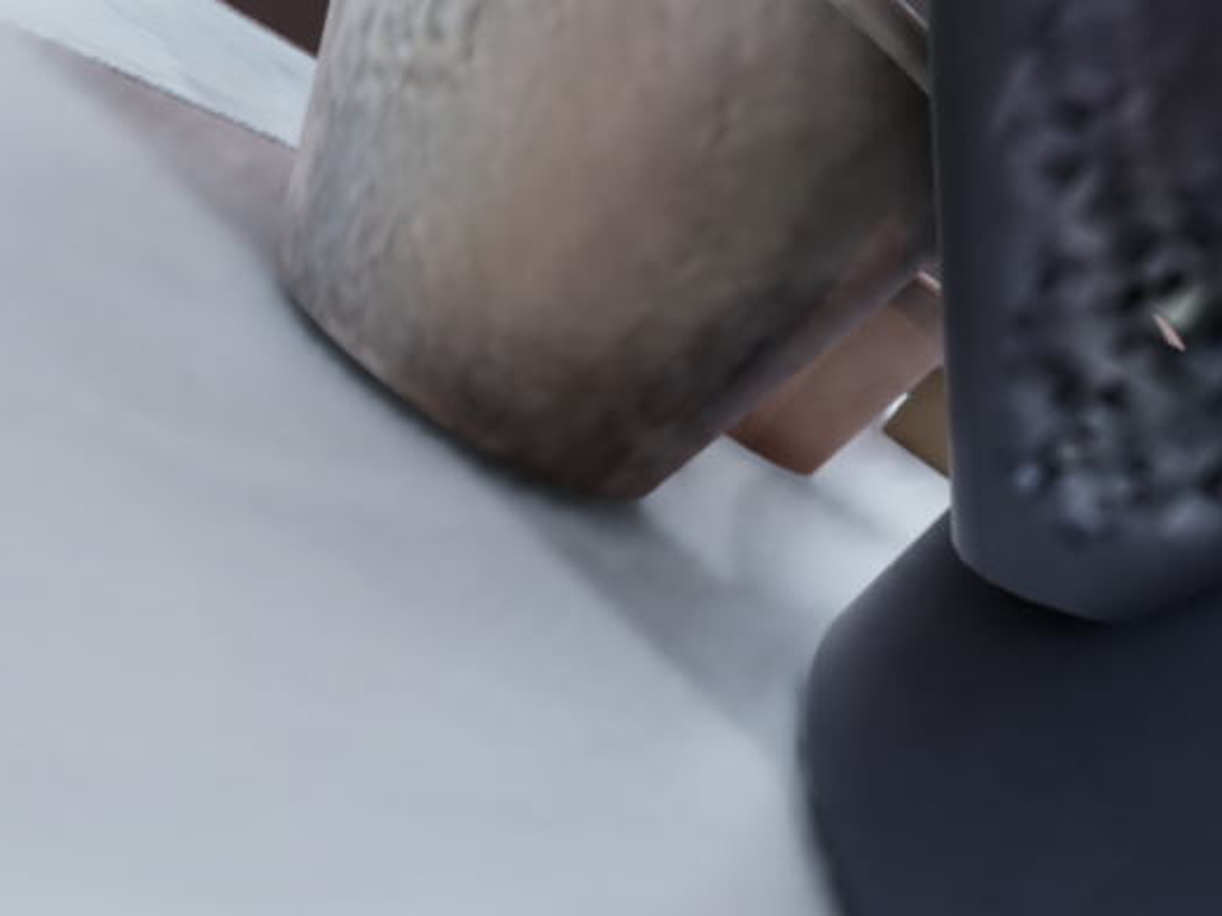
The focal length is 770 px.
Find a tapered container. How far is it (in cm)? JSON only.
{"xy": [634, 274], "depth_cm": 6.9}
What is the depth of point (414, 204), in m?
0.072
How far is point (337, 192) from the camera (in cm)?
7.8
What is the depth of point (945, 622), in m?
0.057
